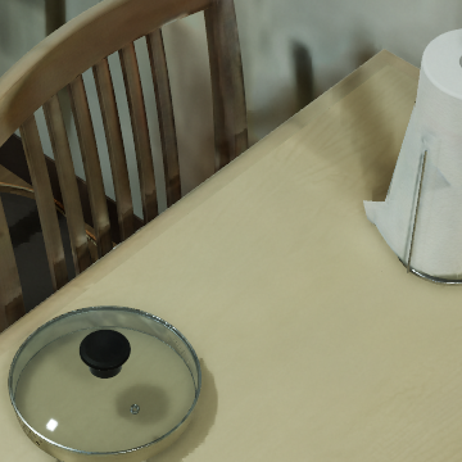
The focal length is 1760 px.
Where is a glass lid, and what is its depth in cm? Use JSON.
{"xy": [135, 401], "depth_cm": 185.5}
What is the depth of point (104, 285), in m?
2.03
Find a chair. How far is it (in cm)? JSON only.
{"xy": [10, 105], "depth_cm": 211.8}
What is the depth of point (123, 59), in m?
2.27
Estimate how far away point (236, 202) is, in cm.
213.2
